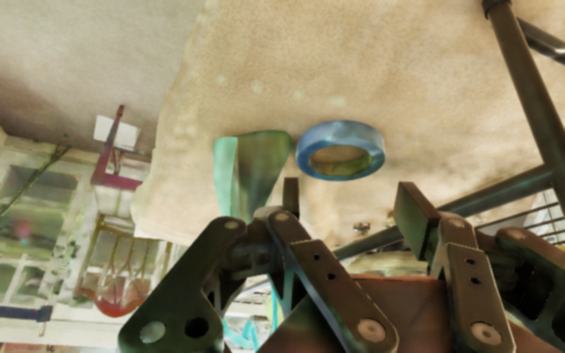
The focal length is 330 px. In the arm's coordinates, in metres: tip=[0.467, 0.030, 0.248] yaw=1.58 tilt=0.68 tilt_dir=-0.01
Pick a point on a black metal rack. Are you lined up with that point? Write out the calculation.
Black metal rack: at (545, 176)
Going straight down, the gripper lands at: (335, 2)
Error right in the picture ≈ 0.107 m
Error up in the picture ≈ 0.004 m
Picture right, in the arm's axes = (cos(yaw), sin(yaw)) = (cos(1.58), sin(1.58)) = (-0.009, 1.000)
Picture up, in the arm's axes = (-sin(yaw), cos(yaw)) = (-1.000, -0.009)
Move = error right * picture right + error up * picture up = 0.107 * (-0.009, 1.000) + 0.004 * (-1.000, -0.009) = (-0.005, 0.107) m
Target = tip + move = (0.467, 0.030) + (-0.005, 0.107) = (0.462, 0.137) m
Length of the move = sqrt((-0.005)^2 + 0.107^2) = 0.107 m
Lined up (within 0.02 m)? 0.107 >= 0.02, so no
